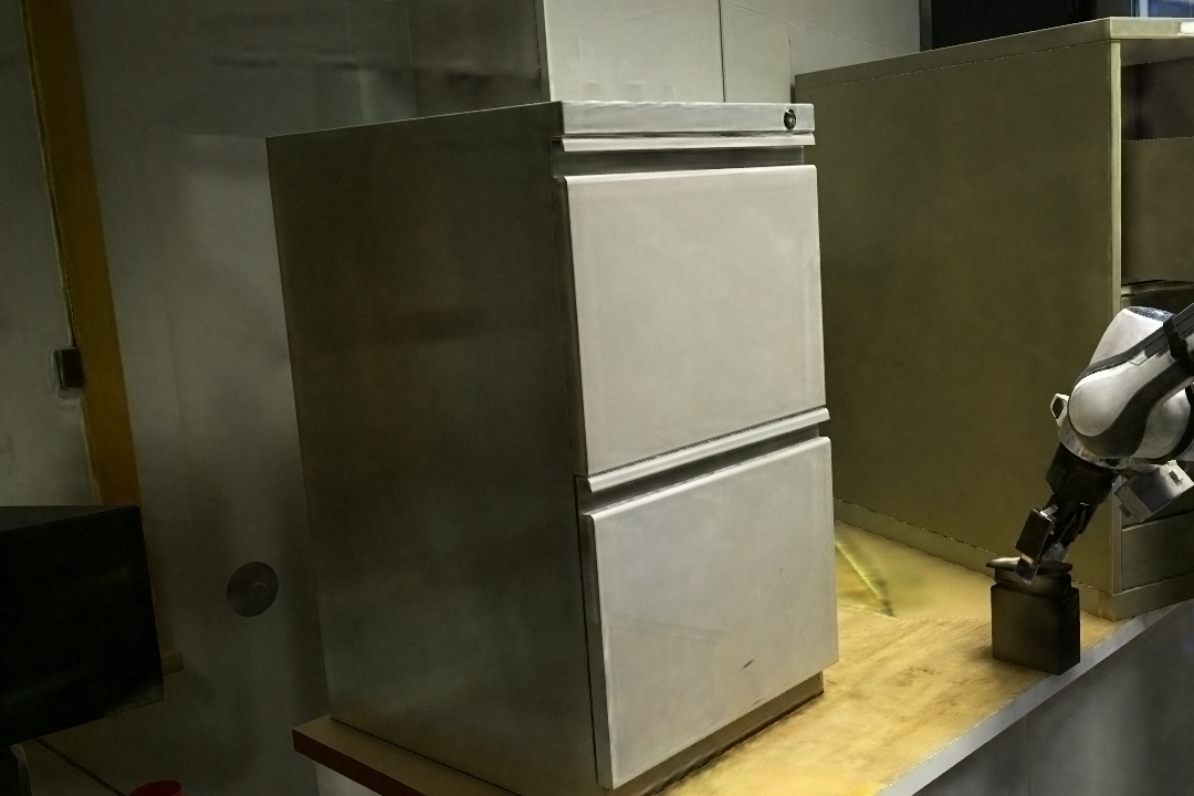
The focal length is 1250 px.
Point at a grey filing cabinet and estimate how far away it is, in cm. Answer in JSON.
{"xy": [488, 305], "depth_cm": 118.2}
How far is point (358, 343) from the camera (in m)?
1.329
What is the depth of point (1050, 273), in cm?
166.4
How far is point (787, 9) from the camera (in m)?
2.127
